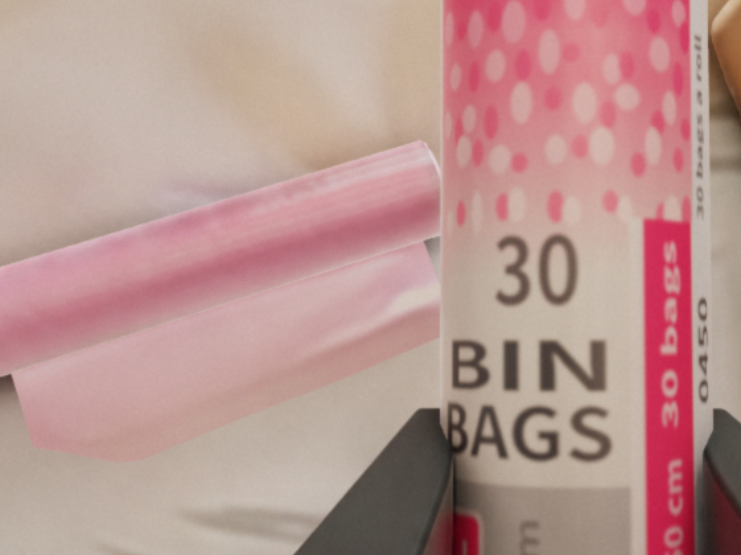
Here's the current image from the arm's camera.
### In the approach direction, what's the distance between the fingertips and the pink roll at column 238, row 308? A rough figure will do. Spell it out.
fourteen centimetres

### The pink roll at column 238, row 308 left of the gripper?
yes

